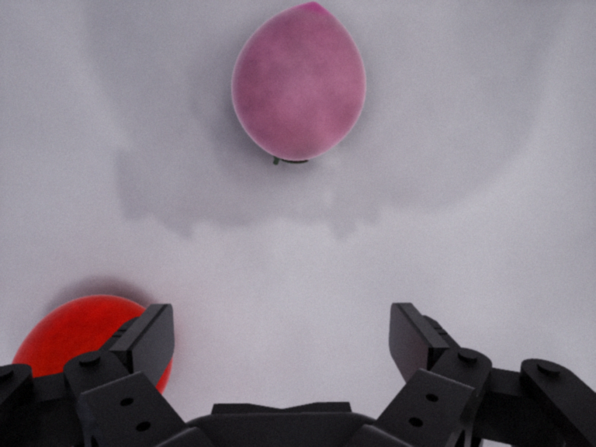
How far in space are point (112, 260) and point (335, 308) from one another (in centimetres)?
14.5

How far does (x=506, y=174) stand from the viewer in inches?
8.49

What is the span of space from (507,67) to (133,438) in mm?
235

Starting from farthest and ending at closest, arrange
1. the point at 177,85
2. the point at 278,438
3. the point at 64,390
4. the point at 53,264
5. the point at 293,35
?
the point at 53,264, the point at 177,85, the point at 293,35, the point at 64,390, the point at 278,438

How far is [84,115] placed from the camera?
203 mm

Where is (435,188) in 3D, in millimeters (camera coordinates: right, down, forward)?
(83, -21, 217)

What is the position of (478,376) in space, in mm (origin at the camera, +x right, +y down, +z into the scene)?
(45, 38, 90)

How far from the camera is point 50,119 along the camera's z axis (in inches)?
7.98

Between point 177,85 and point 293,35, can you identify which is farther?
point 177,85

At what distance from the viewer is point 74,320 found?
191 mm

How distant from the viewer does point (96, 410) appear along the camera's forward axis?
0.227 ft

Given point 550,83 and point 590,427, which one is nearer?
point 590,427

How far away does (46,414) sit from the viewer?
8.7 cm

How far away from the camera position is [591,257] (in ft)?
0.758

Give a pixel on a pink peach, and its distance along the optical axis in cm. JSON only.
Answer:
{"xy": [297, 60], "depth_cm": 14.2}

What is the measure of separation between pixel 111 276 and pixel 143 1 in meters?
0.159

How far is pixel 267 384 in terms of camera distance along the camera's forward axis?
9.90 inches

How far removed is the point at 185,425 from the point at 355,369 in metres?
0.204
